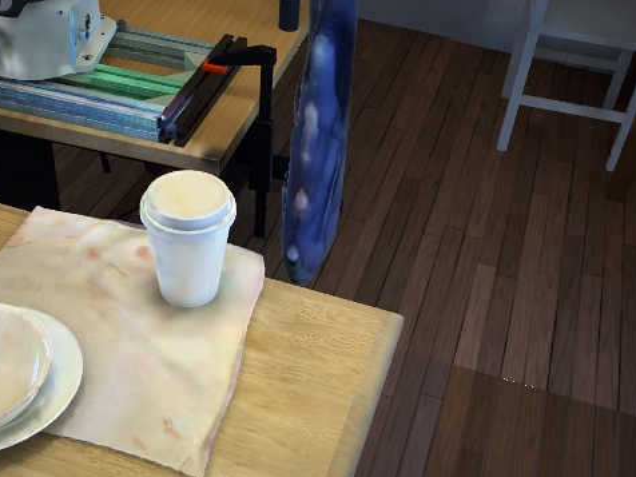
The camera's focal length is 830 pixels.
> How far into the scene is the white paper cup at <186, 263>, counting from the camera in m?
0.78 metres
> Verify: point <44, 436> has smaller depth from the camera than point <361, 215>.
yes
> Is it point <493, 310> or point <629, 452> that's farther from the camera?
point <493, 310>
> Does point <373, 321> appear deeper in the image than point <416, 261>?
no
> Depth to point <576, 295>, please. I need it in m.
2.27 metres
